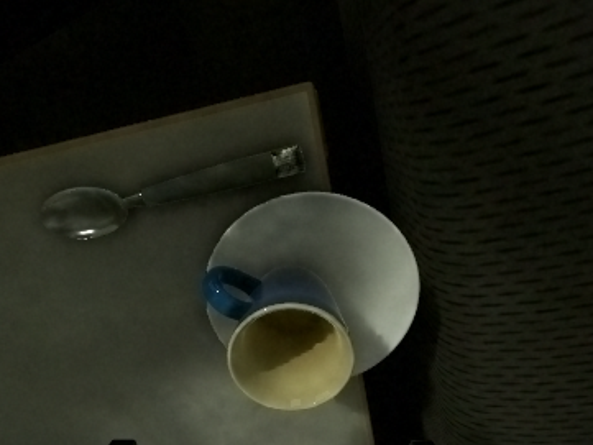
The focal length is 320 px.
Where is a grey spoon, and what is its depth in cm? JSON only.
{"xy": [84, 220], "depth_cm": 20.2}
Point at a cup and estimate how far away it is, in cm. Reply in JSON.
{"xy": [317, 358], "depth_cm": 18.6}
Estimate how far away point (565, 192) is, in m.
0.199
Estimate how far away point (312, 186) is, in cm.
19.6
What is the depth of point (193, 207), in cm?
20.1
